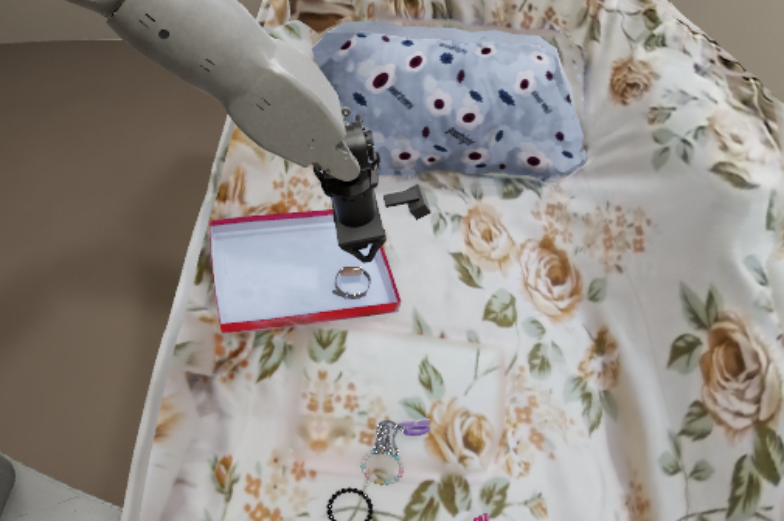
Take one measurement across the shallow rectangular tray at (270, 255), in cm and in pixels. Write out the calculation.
Real size: about 30.0 cm
Edges: (213, 278), (386, 257)
Size in pixels = sqrt((386 - 213)^2 + (278 - 257)^2) = 174 px
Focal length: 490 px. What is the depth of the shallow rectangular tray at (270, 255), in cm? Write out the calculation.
Distance from the camera = focal length * real size / size in pixels = 490 * 30.0 / 174 = 84.5 cm
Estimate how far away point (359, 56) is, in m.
0.94
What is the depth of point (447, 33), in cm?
95.4
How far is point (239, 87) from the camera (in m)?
0.47
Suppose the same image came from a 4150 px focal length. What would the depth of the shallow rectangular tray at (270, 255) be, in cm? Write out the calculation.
Distance from the camera = focal length * real size / size in pixels = 4150 * 30.0 / 174 = 715.5 cm
